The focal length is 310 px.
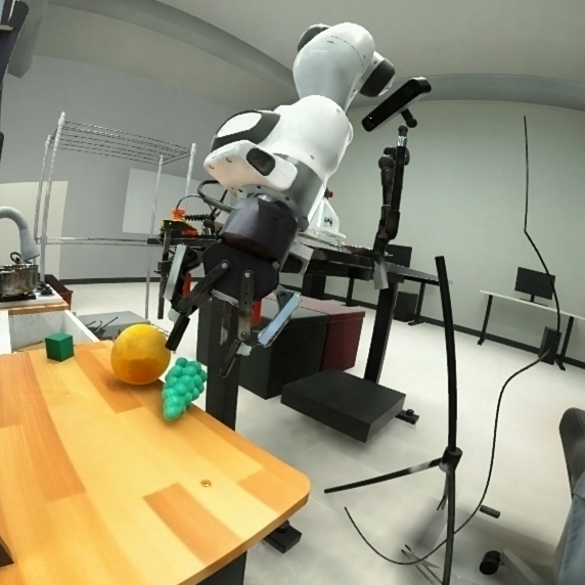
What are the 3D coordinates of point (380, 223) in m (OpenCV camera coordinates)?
(0.160, -0.127, 0.546)

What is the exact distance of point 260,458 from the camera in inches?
8.48

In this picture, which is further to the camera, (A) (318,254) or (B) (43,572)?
(A) (318,254)

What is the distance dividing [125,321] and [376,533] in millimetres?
1788

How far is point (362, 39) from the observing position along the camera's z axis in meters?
0.414

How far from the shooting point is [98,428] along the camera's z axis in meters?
0.209

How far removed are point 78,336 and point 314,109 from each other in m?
0.584

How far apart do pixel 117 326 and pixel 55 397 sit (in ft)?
5.522

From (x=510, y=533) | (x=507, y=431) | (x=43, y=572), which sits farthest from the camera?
(x=507, y=431)

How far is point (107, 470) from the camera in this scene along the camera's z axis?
16.3 cm

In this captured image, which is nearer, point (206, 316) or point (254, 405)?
point (254, 405)

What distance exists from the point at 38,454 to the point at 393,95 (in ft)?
2.148

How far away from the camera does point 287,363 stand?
160.1 centimetres

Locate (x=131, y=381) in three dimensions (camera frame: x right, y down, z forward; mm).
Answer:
(-172, 93, 293)

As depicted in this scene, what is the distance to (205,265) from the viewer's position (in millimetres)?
307

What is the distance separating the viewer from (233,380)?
0.745 metres

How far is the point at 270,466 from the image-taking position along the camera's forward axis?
0.679 ft
